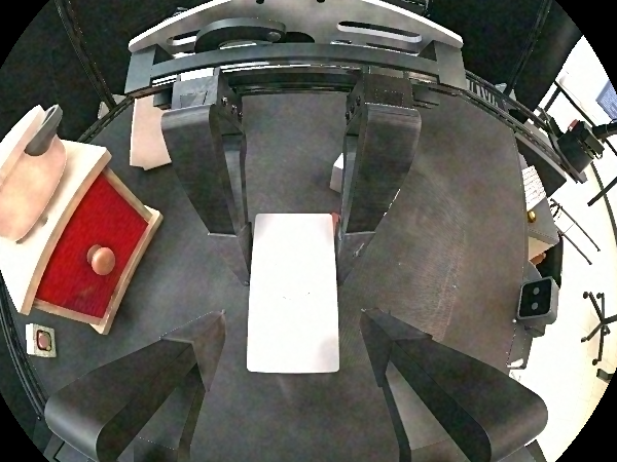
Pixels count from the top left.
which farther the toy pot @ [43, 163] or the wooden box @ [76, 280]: The wooden box.
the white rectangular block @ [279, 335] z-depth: 83 millimetres.
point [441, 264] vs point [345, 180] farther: Point [441, 264].
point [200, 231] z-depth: 222 millimetres.
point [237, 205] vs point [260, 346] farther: Point [237, 205].
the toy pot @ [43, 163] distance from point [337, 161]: 259 millimetres.
